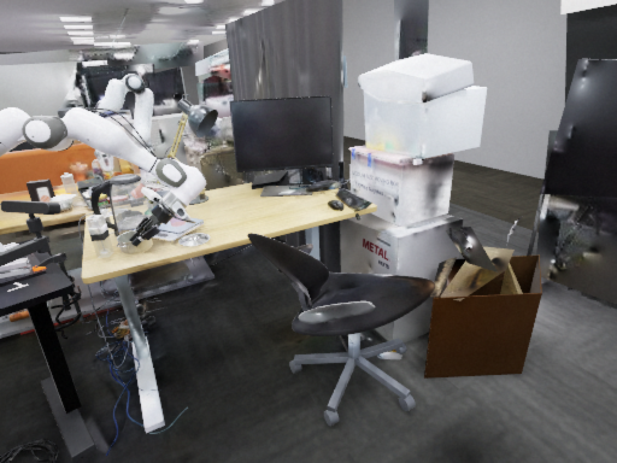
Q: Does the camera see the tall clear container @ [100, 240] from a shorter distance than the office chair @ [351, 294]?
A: yes
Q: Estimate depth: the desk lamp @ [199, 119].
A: ~5.2 feet
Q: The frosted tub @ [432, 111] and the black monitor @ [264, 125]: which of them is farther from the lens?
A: the black monitor
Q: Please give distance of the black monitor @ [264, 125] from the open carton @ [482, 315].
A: ~4.5 feet
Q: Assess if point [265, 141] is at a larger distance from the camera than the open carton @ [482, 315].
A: yes
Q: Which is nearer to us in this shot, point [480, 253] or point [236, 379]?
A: point [480, 253]
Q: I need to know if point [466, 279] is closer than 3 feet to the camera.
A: no
